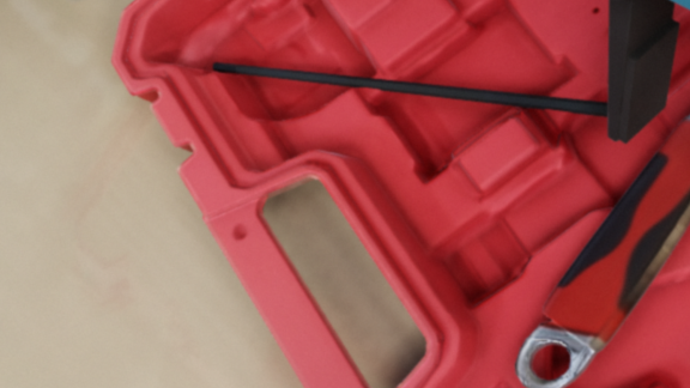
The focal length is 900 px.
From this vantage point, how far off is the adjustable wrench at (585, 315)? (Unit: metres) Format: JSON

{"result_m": 0.308}

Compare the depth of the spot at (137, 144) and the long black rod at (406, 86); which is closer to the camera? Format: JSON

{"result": "long black rod at (406, 86)"}

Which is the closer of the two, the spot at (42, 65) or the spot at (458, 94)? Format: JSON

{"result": "spot at (458, 94)"}

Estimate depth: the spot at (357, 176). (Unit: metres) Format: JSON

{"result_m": 0.343}

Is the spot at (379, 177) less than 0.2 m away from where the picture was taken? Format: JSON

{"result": false}

